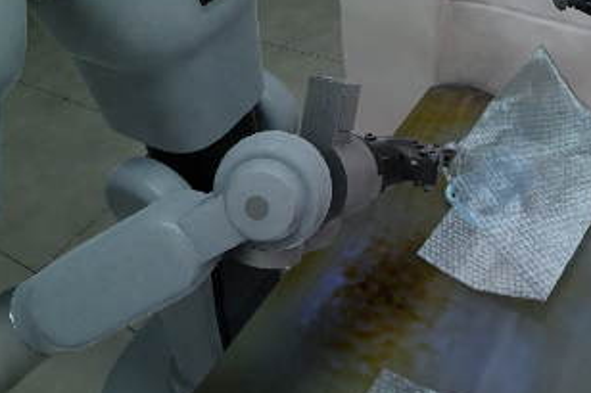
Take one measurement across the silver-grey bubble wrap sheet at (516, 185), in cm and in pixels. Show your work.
Real size ≈ 32.0 cm
Edge pixels: (461, 281), (573, 88)
Size in the image = √((573 - 461)² + (281 - 88)²) = 223 px
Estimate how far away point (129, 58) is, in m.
0.668
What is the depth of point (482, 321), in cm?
82.4
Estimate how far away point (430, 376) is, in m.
0.777
